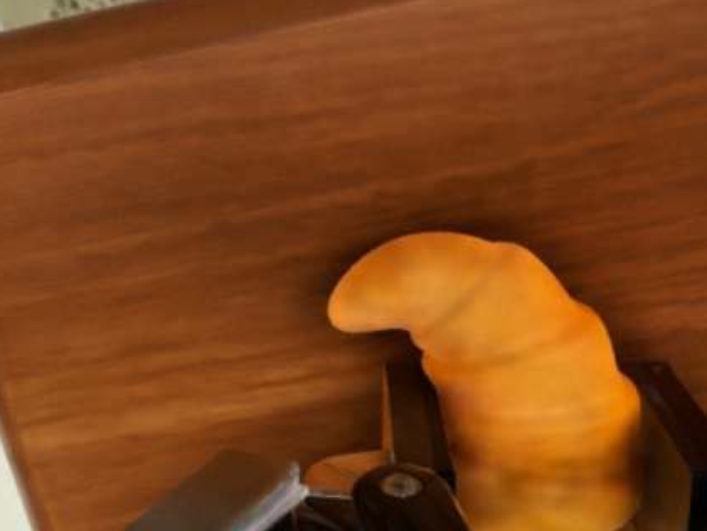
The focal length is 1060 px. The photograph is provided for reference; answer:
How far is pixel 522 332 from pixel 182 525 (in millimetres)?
59

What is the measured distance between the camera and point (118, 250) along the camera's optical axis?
164 mm

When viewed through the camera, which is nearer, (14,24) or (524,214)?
(524,214)

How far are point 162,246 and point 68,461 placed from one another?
41 mm

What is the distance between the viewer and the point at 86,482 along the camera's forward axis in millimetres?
176

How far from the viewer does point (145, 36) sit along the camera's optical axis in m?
0.16

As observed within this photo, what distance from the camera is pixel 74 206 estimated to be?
162 mm

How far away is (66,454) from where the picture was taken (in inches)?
6.86

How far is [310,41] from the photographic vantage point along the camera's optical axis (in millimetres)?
156

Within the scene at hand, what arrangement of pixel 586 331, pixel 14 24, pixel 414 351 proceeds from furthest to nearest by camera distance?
1. pixel 14 24
2. pixel 414 351
3. pixel 586 331

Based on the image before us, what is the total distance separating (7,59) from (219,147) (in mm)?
35

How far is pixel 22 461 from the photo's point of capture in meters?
0.17

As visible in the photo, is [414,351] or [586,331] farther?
[414,351]

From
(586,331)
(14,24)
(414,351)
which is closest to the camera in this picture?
(586,331)

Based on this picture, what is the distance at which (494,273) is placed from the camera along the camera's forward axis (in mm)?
147

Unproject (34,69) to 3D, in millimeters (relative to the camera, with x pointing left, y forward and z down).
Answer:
(48, 157, -29)

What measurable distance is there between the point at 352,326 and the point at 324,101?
3.4 centimetres

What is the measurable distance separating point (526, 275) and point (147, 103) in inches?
2.42

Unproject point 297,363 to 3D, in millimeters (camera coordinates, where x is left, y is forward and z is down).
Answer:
(9, 170, 16)

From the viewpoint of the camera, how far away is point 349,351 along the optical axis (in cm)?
17.0

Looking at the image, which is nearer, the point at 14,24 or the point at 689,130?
the point at 689,130

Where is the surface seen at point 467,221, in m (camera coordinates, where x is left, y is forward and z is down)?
(-0.018, 0.164, -0.007)
